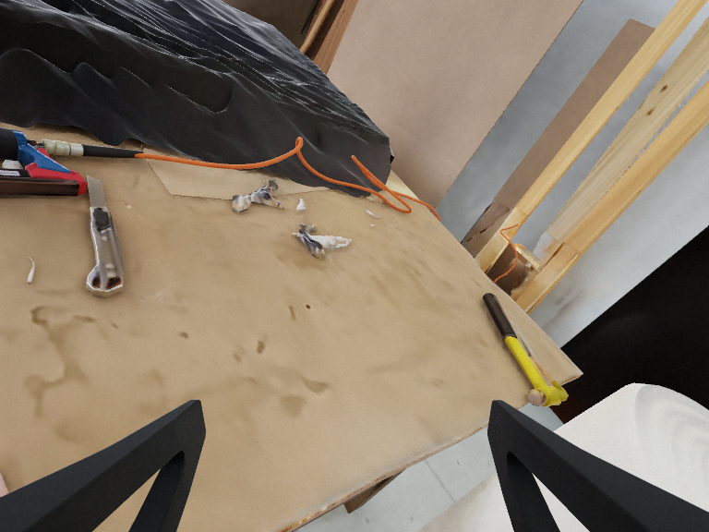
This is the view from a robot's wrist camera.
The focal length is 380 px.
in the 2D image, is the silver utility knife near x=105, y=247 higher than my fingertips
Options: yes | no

yes

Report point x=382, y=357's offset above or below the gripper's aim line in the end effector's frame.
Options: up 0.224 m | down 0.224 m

down 0.224 m

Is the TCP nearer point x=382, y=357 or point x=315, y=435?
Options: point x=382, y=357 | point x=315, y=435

point x=315, y=435

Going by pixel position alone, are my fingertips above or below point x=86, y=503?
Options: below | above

above

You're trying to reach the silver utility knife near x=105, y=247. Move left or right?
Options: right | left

left

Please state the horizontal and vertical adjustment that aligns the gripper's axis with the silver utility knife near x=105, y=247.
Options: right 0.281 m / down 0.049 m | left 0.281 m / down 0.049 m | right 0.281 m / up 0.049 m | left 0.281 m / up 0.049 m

left 0.281 m / down 0.049 m

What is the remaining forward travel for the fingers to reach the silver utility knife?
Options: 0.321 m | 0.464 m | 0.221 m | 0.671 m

0.321 m

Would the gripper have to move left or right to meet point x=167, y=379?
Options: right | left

left

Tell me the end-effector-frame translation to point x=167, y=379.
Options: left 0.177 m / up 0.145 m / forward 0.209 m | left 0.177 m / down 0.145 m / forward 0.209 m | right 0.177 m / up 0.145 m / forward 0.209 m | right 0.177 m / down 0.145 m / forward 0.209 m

left 0.177 m / down 0.145 m / forward 0.209 m

